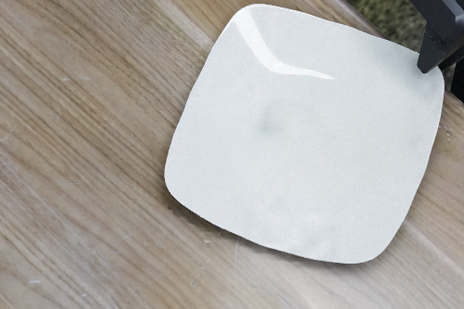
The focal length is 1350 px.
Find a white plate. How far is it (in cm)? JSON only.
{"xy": [322, 129], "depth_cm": 116.6}
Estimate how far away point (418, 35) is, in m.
2.17
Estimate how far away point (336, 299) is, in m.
1.11
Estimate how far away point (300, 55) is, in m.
1.19
